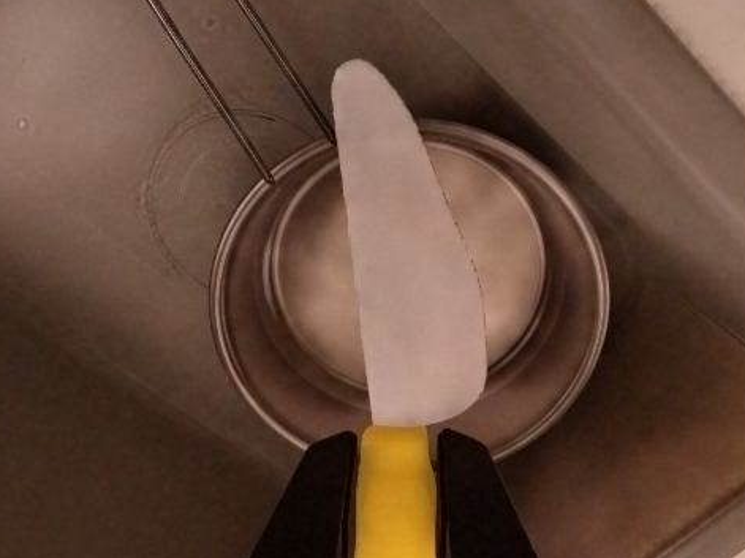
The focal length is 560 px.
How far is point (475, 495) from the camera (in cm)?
10.6
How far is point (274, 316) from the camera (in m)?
0.168
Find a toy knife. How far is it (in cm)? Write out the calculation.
Location: (410, 239)
Endpoints: (361, 335), (485, 330)
Size in the image = sqrt((485 - 361)^2 + (335 - 330)^2) = 124 px
True size ≈ 2.6 cm
Distance = focal length * true size / size in the image = 560 * 2.6 / 124 = 11.7 cm
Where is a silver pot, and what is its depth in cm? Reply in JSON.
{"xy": [282, 239], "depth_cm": 16.1}
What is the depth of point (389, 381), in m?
0.119
